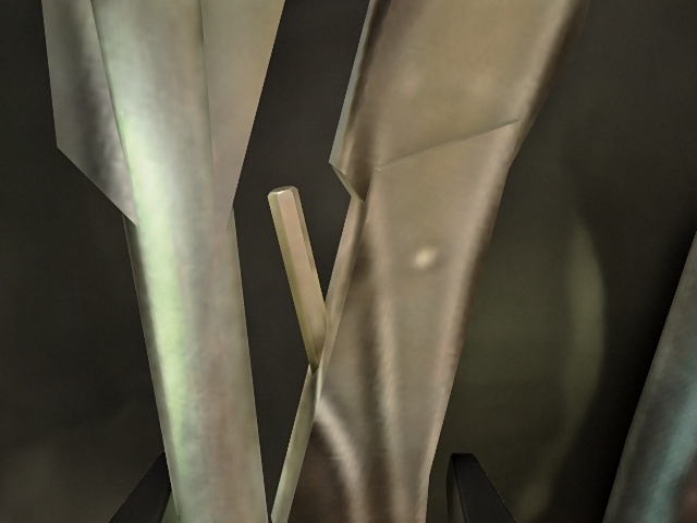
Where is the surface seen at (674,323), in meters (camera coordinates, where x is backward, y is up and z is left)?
(-0.146, -0.014, -0.076)

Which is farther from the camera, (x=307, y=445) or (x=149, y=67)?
(x=307, y=445)

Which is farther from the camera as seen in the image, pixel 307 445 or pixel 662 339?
pixel 662 339

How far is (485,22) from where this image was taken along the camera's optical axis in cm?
8.3

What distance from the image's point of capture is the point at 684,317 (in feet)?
0.47

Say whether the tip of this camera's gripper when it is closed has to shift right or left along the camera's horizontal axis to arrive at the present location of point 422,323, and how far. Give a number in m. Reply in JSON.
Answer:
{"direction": "right", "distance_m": 0.018}

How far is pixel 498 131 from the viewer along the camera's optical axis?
0.09 metres

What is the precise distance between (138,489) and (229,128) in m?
0.06

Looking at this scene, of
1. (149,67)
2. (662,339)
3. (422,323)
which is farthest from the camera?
(662,339)

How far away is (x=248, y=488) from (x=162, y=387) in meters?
0.02

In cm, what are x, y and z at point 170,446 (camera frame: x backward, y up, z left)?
(-9.4, -2.8, 2.7)

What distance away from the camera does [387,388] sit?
0.10 metres

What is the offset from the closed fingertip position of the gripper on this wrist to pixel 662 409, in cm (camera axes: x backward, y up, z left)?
(-3.3, 0.3, -8.1)

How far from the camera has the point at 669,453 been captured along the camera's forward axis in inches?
5.82

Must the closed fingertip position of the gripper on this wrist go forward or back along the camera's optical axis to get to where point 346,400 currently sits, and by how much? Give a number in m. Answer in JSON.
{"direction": "back", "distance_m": 0.021}

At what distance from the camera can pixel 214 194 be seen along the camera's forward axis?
8.2 cm

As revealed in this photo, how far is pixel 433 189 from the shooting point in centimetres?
8.7

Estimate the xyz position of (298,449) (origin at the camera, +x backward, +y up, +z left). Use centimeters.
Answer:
(-9.9, -3.0, 0.8)

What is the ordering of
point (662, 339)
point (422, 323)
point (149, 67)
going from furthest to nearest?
point (662, 339)
point (422, 323)
point (149, 67)

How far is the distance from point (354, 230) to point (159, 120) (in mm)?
30

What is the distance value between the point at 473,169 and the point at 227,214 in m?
0.04

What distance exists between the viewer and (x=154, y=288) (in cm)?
8.3

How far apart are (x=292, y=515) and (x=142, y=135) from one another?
6.2cm

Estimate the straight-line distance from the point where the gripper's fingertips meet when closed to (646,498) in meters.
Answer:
0.09

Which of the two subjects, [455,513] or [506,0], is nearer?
[506,0]

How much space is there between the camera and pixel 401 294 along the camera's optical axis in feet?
0.30

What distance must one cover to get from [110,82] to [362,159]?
3.3cm
